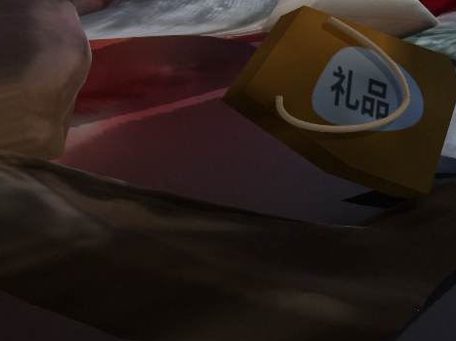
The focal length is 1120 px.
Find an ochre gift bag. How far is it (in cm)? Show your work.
Location: (346, 94)
Edges: (317, 167), (366, 27)
Size in the image = sqrt((366 - 317)^2 + (167 - 27)^2) = 148 px
Physical size ≈ 14.3 cm
Distance from the camera = focal length * physical size / size in the image = 1120 * 14.3 / 148 = 108.2 cm
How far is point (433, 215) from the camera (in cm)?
106.6
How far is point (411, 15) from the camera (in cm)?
110.4
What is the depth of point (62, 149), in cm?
101.9
